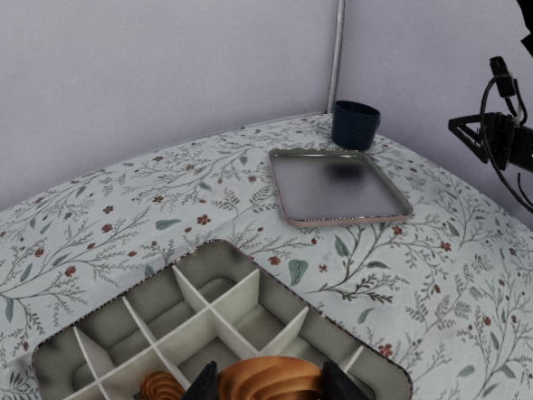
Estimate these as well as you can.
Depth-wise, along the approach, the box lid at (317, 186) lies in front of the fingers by 280 mm.
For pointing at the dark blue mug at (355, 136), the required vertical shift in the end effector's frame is up.
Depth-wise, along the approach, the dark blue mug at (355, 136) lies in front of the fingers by 388 mm.
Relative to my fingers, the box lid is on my right.
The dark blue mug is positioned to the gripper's right.
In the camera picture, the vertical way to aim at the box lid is up.
